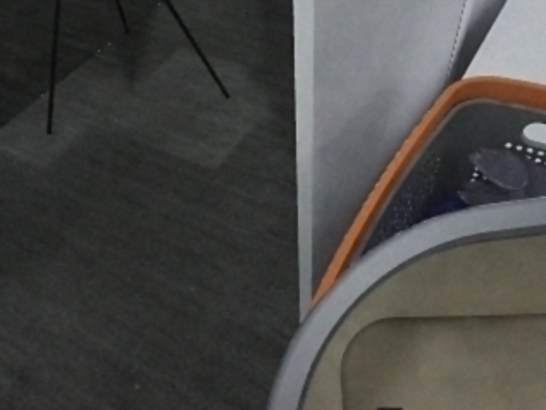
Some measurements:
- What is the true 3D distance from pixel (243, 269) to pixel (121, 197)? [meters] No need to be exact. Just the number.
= 0.5
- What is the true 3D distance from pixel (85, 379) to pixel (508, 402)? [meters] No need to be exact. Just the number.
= 1.2
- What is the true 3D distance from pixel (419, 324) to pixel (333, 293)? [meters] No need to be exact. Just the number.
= 0.2
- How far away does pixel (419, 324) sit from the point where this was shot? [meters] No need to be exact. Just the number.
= 0.3
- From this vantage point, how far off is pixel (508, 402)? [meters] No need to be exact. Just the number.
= 0.3
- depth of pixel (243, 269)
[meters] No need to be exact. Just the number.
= 1.5
